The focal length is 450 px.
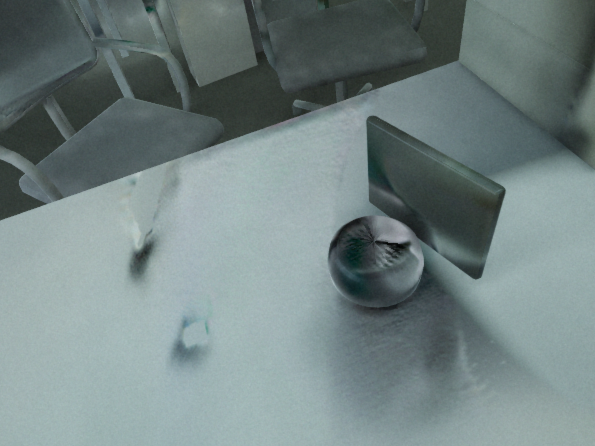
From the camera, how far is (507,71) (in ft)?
2.42

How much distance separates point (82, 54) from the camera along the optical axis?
4.470 ft

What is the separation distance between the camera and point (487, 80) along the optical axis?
79.3 centimetres

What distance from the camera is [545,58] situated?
0.65 m

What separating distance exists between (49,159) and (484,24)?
4.037 ft

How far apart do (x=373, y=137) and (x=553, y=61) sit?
312 millimetres

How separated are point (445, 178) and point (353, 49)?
1160mm

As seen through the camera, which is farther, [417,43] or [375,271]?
[417,43]

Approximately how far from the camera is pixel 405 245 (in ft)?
1.68

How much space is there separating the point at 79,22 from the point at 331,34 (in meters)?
0.83

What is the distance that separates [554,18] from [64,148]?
131.2 centimetres

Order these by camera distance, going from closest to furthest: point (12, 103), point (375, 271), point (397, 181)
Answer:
point (375, 271), point (397, 181), point (12, 103)

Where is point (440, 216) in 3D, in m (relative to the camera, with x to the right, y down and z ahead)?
(0.157, -0.007, 0.504)

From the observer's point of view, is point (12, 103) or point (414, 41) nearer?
point (12, 103)

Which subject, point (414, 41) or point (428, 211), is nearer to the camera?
point (428, 211)

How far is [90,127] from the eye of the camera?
4.655 feet

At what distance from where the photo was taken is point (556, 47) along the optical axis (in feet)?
2.04

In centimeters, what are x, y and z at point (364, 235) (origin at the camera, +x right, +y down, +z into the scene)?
(7.7, 1.4, 52.8)

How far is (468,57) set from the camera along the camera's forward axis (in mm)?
824

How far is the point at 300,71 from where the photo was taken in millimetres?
1453

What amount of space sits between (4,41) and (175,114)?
505 mm

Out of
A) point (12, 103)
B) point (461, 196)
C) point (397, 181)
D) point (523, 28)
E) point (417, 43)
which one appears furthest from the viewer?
point (417, 43)

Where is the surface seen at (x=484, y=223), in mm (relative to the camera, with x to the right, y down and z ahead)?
(182, 0, 452)
